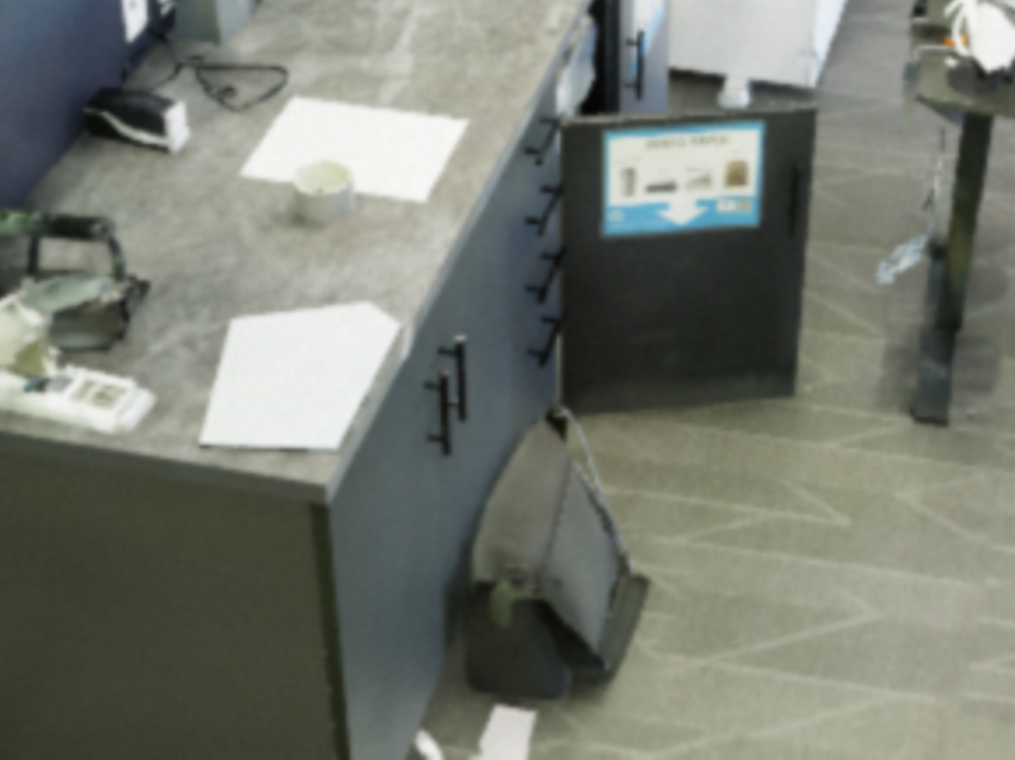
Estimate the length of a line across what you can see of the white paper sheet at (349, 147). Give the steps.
Real size ≈ 28.6 cm
Endpoints: (263, 136), (446, 161)
Size in the image = √((446 - 263)² + (161 - 136)²) = 185 px
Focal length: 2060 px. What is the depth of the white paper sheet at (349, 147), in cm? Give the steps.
Depth = focal length · real size / size in the image = 2060 · 28.6 / 185 = 318.5 cm
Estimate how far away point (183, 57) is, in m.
3.313
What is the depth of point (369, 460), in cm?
271.4
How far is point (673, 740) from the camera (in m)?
3.321
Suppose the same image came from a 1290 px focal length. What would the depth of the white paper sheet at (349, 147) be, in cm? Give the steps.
Depth = focal length · real size / size in the image = 1290 · 28.6 / 185 = 199.4 cm
